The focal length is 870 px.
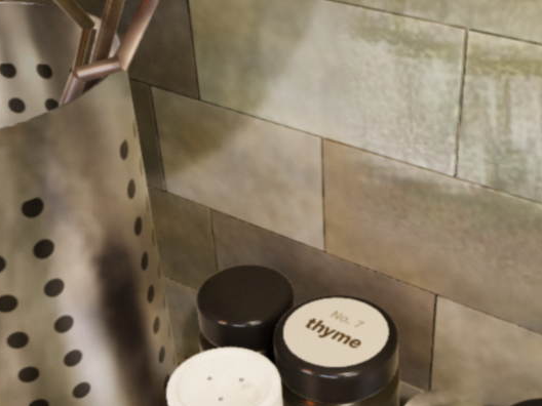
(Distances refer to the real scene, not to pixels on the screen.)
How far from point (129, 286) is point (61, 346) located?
3.1 cm

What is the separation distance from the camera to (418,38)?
25.9cm

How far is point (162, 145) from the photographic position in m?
0.358

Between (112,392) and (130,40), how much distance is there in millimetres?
125

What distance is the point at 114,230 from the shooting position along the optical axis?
0.289 metres

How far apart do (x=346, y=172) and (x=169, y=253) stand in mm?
120

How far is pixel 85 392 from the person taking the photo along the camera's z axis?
0.302 meters

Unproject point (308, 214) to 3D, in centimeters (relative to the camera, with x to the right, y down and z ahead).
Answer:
(1.4, 0.5, 32.4)

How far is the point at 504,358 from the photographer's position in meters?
0.295

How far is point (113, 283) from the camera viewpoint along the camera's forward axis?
0.967 ft

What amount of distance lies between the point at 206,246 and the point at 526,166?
0.520 feet

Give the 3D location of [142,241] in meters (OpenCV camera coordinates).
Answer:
(-0.045, 0.014, 0.308)

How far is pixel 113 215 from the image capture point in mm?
287

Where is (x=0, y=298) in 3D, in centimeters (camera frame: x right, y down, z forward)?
(-8.3, 3.0, 27.0)

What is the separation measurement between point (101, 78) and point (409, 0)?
9.7 cm

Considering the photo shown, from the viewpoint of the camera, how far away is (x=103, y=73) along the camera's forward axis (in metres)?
0.268

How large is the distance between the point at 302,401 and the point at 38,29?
170mm

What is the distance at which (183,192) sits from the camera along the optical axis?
1.196ft
